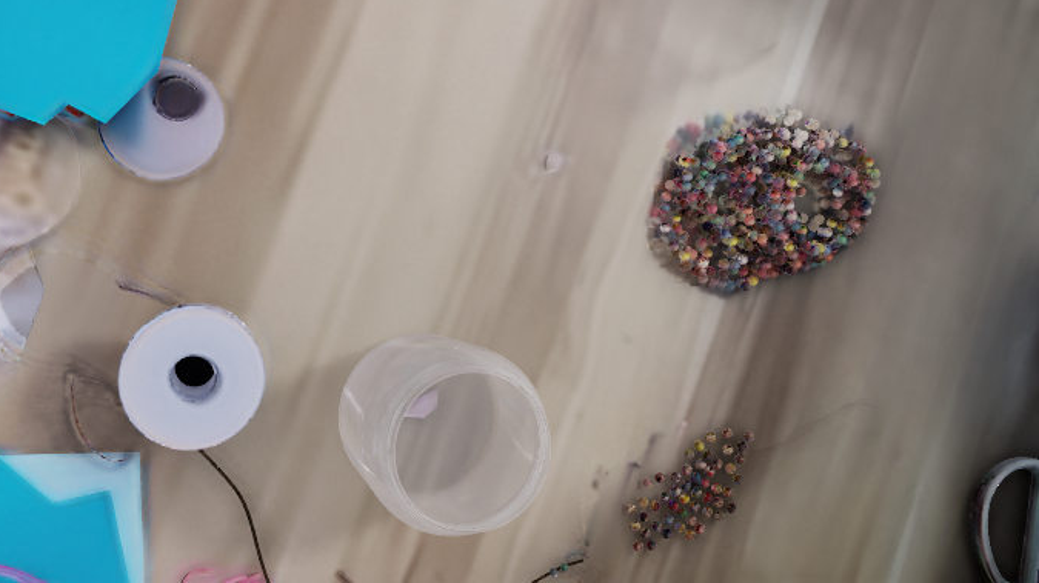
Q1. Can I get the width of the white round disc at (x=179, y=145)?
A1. around 5.7 centimeters

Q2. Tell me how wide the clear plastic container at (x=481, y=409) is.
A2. around 7.8 centimeters

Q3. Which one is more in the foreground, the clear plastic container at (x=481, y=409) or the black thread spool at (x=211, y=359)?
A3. the black thread spool

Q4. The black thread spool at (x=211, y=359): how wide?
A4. around 6.0 centimeters

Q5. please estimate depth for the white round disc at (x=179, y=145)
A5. around 53.2 centimeters

